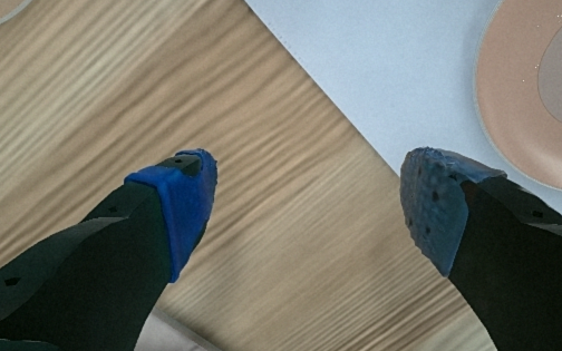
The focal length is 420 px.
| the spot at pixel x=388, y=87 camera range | 6.3 in. |
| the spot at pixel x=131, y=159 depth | 6.8 in. |
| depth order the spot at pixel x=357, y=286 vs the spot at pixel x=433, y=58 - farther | The spot at pixel x=357, y=286. |
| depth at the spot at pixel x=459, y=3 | 6.0 in. |
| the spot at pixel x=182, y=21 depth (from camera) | 6.2 in. |
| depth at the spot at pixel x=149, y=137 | 6.7 in. |
